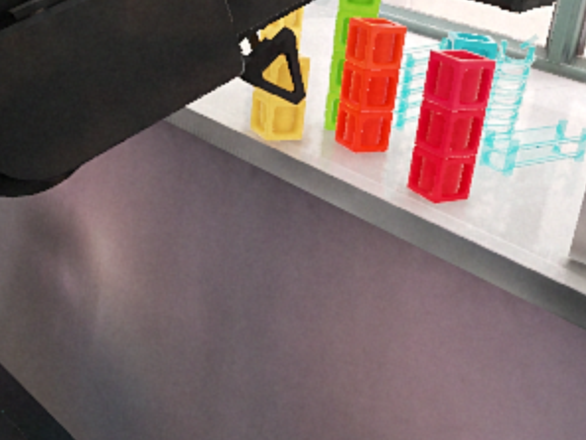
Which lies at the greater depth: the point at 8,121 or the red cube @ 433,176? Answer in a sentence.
My answer is the red cube @ 433,176.
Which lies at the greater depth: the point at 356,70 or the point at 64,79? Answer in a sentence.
My answer is the point at 356,70.
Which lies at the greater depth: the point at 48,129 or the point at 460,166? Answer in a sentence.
My answer is the point at 460,166.
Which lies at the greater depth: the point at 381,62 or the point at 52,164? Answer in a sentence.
My answer is the point at 381,62.
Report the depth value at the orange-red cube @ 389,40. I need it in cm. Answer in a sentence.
The camera is 87.5 cm from the orange-red cube @ 389,40.
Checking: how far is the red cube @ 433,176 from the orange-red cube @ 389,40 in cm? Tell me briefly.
Roughly 16.8 cm in a straight line.
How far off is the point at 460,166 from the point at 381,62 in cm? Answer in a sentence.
The distance is about 15.7 cm.
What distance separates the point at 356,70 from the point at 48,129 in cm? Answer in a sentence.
The distance is about 49.5 cm.
